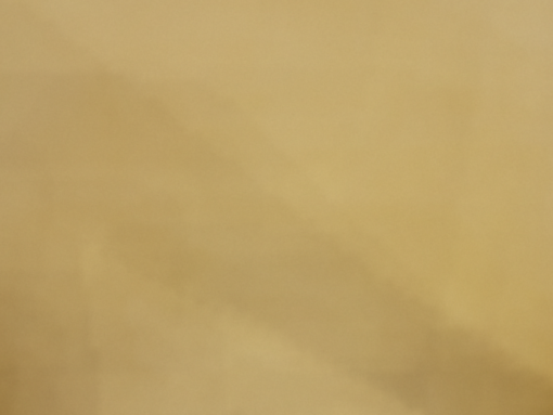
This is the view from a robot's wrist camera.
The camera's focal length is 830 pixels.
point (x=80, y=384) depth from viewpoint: 3.6 inches
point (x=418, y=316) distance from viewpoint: 3.4 inches
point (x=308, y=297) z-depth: 3.4 inches
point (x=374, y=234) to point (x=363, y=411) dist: 0.9 inches
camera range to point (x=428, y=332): 3.4 inches
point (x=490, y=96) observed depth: 2.9 inches
